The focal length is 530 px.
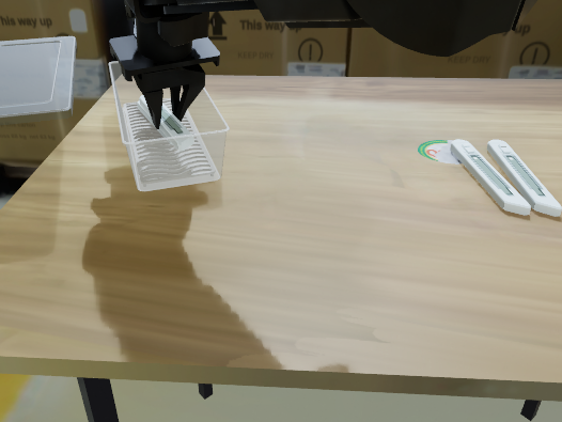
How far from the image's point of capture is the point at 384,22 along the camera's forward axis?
10.97 inches

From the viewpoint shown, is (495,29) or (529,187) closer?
(495,29)

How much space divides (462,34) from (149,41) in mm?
342

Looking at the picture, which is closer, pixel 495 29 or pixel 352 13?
pixel 495 29

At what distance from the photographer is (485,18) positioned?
249mm

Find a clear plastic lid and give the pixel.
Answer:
(26,68)

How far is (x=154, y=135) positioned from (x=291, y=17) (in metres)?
0.37

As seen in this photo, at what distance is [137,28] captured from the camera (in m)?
0.51

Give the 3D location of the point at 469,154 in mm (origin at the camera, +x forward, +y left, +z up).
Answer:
(619, -215, 65)

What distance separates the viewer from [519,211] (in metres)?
0.53

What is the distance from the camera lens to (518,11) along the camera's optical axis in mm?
249

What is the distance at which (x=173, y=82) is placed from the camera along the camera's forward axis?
53.9cm

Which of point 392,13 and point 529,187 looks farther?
point 529,187

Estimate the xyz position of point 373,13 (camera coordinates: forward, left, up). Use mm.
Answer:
(278, -48, 104)

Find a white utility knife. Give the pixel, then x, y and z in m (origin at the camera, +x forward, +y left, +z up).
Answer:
(512, 200), at (0.535, -0.226, 0.011)

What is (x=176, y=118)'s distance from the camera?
0.61m

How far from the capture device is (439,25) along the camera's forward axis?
0.26m

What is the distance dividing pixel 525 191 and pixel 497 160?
0.08 metres

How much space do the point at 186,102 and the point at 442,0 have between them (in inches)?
14.85
